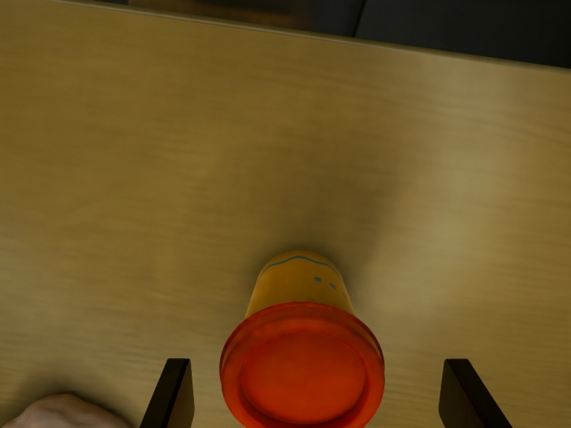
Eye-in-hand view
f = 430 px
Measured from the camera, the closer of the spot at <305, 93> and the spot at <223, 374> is the spot at <223, 374>.
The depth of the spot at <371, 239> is 7 inches.
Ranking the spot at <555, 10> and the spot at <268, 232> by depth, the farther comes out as the spot at <555, 10>.
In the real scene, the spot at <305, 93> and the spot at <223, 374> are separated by 4 inches, point to point.
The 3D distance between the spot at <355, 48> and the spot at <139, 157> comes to 4 inches.
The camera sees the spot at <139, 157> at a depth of 6 inches.
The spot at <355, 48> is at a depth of 6 inches.
